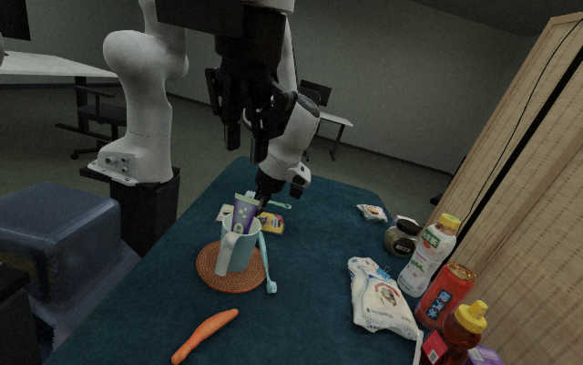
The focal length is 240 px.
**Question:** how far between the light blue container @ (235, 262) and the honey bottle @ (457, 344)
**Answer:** 406 millimetres

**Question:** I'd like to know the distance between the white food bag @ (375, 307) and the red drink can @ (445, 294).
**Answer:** 141 millimetres

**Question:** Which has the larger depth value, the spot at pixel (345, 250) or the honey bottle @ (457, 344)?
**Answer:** The spot at pixel (345, 250)

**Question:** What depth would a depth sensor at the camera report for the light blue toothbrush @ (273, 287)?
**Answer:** 487 millimetres

